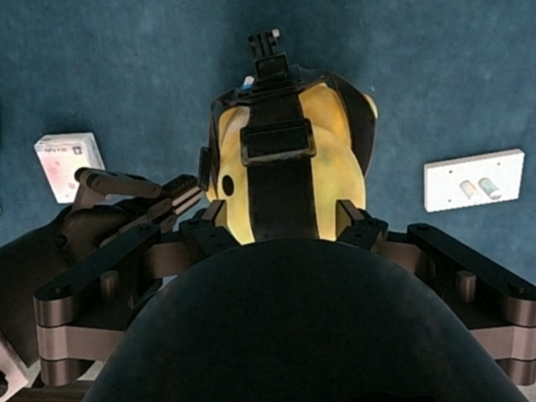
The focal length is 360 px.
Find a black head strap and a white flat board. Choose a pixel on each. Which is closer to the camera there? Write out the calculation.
Black head strap: at (291, 200), depth: about 18.5 cm
White flat board: at (454, 181), depth: about 39.8 cm
Compare the depths: 18.5 < 39.8
Closer to the camera: black head strap
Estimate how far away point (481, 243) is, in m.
0.46
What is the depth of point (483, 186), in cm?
38.9
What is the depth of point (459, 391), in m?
0.04
